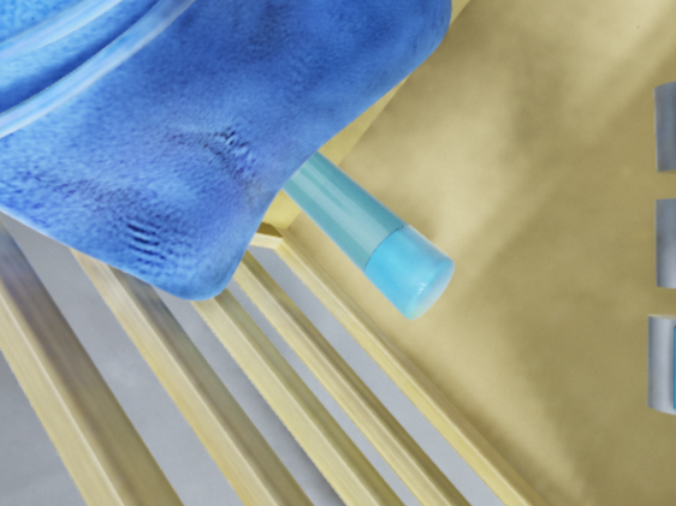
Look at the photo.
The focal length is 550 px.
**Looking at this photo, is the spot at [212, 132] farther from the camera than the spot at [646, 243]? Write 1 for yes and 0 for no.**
0

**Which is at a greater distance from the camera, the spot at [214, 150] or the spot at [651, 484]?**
The spot at [651, 484].

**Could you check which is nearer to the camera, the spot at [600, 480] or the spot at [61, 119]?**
The spot at [61, 119].

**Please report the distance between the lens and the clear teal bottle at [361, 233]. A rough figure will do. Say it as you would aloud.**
Thirty centimetres.

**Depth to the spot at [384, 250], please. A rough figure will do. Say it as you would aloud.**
Twenty-nine centimetres.

